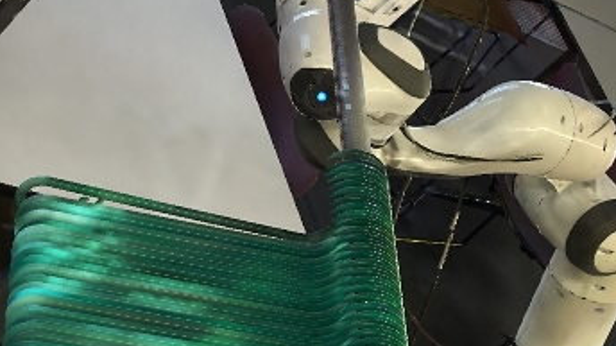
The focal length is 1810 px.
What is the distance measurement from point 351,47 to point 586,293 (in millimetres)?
854

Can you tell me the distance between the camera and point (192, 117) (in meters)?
3.090

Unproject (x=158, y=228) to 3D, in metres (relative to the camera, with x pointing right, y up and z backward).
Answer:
(-0.125, -0.046, -1.506)

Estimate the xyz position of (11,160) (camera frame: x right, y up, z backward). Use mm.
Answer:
(-439, 19, -2667)

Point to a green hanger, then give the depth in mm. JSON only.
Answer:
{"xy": [296, 237], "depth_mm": 1549}

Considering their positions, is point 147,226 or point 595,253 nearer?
point 147,226

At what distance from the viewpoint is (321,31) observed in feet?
6.444

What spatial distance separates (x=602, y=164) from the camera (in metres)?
2.216

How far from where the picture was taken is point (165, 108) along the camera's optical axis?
304.9 cm

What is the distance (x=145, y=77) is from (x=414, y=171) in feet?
3.336

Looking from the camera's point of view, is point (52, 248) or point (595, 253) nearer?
point (52, 248)

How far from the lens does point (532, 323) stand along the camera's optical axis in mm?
2420

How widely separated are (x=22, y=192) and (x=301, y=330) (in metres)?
0.260

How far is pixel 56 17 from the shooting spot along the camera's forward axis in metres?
2.997

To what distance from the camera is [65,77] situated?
2901 millimetres

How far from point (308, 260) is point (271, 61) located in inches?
75.75

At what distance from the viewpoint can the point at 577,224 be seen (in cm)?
222.9
